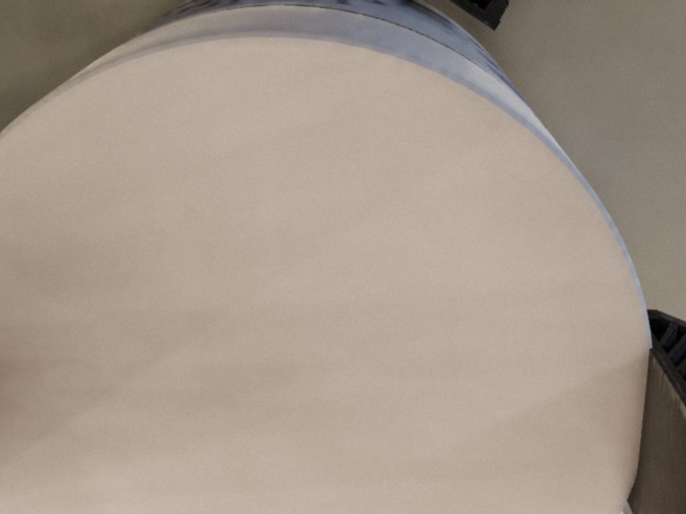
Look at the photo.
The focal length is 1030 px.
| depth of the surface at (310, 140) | 126 millimetres |
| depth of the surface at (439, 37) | 154 millimetres |
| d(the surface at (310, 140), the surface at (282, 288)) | 20 millimetres |
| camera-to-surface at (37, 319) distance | 134 millimetres |
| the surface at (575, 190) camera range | 128 millimetres |
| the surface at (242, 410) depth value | 139 millimetres |
